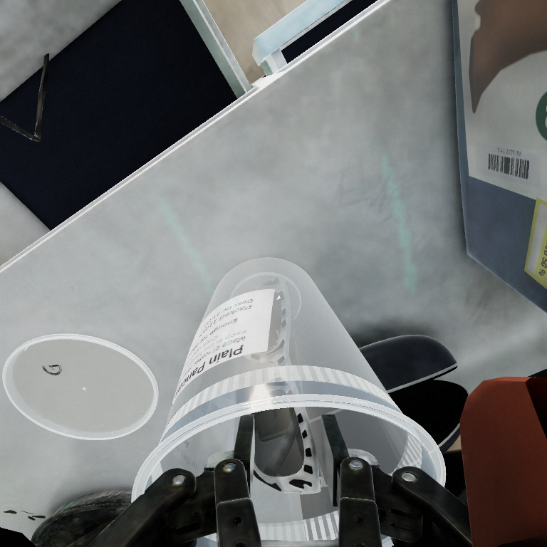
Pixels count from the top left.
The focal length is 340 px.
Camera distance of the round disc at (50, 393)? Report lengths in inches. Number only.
10.7
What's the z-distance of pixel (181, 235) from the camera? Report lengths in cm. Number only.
21.6
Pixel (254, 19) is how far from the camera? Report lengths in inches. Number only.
26.0
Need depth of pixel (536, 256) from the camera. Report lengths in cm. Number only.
15.7
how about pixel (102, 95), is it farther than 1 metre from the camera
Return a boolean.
False
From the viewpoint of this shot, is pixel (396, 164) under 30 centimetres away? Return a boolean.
True
